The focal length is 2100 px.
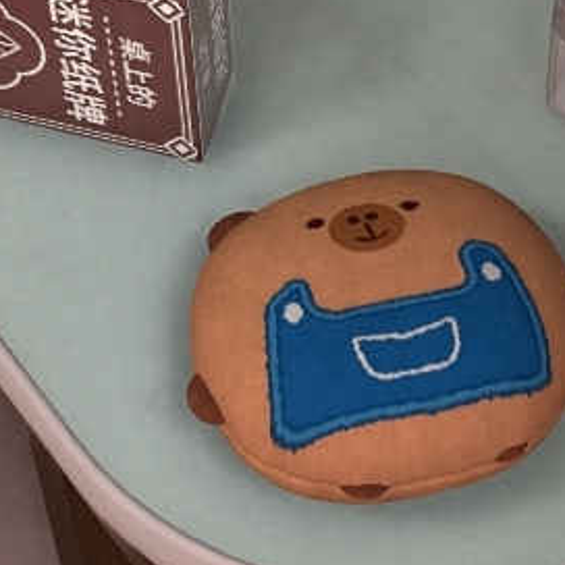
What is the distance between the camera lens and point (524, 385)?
300 mm

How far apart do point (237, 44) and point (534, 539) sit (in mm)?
111

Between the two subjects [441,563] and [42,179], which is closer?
[441,563]

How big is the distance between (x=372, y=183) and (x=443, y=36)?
6.6 centimetres

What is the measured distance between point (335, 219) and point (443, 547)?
0.052 meters

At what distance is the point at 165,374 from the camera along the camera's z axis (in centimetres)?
33.4

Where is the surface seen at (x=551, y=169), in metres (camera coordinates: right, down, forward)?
(0.046, -0.019, 0.356)

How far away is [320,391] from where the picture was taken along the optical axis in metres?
0.296

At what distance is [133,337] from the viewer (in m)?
0.339

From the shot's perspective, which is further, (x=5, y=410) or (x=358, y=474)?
(x=5, y=410)

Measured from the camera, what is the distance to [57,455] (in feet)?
1.094

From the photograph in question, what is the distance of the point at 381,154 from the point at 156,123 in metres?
0.039

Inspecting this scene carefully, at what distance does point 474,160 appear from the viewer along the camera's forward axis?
14.10 inches

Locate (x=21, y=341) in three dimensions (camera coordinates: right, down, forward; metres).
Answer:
(-0.042, 0.010, 0.339)

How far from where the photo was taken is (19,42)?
348 mm

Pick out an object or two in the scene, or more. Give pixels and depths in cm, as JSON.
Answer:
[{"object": "maroon card box", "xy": [7, 15], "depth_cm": 34.3}, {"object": "brown plush capybara", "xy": [331, 283], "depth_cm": 30.4}]

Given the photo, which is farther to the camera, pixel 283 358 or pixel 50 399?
pixel 50 399

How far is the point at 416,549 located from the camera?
314 millimetres
